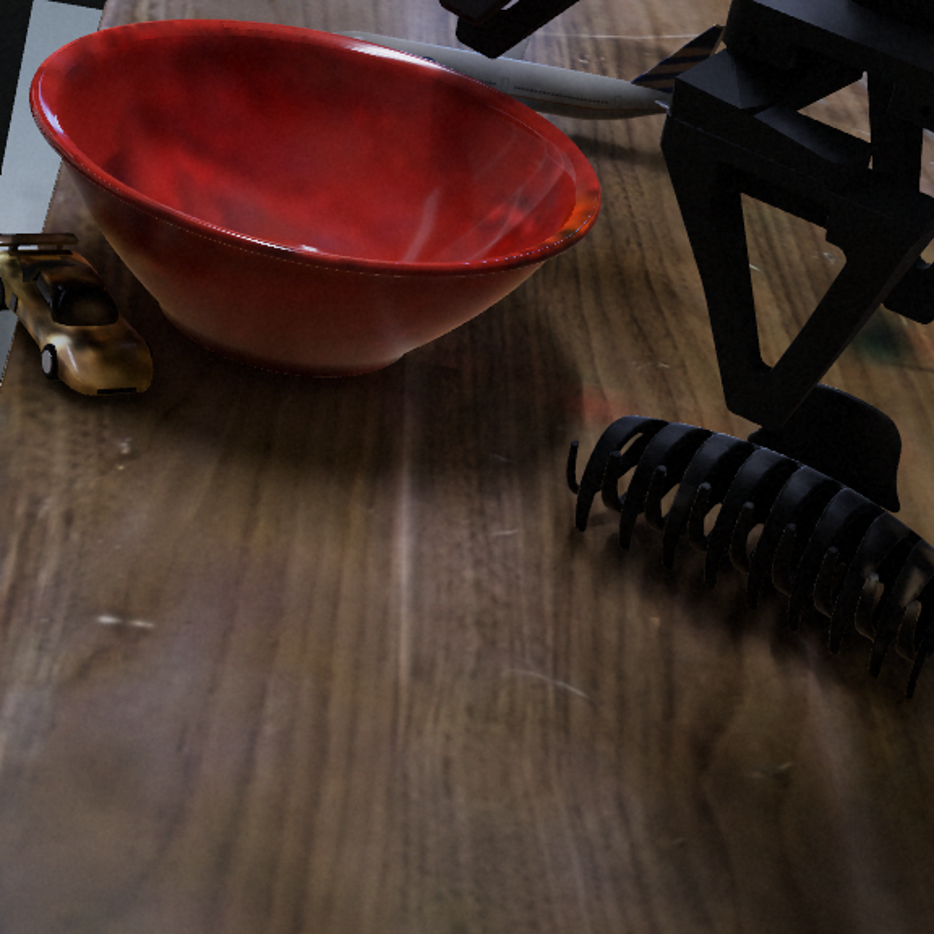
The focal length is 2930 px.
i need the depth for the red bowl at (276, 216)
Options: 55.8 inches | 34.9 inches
34.9 inches
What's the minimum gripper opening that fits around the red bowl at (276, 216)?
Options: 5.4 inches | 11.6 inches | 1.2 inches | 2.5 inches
5.4 inches
